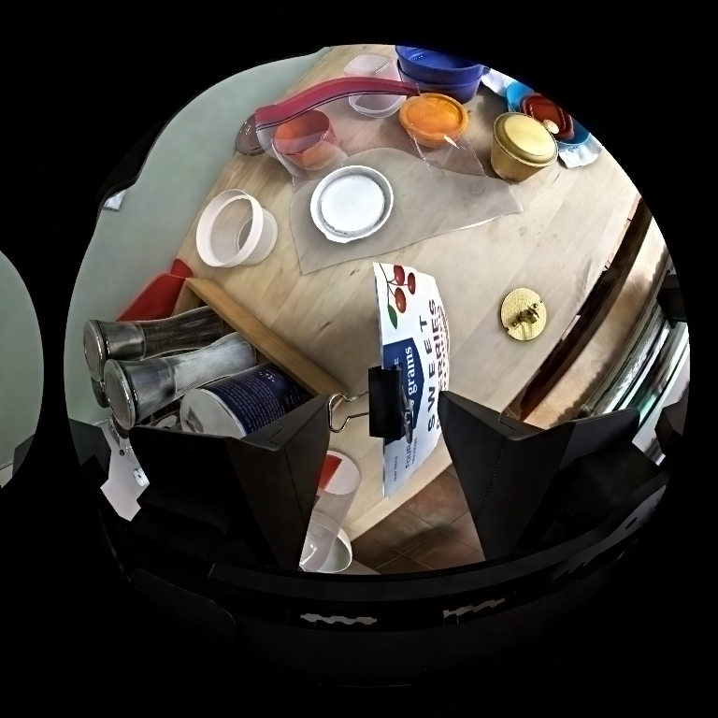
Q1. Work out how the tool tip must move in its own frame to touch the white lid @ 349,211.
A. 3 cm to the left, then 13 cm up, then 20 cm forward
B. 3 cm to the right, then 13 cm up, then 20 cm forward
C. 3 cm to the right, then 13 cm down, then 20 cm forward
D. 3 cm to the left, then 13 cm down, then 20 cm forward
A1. A

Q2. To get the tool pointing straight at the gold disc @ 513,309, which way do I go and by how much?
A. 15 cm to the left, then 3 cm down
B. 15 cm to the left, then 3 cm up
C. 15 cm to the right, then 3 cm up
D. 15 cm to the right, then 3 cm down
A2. C

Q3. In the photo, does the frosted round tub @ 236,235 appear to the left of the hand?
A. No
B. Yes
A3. B

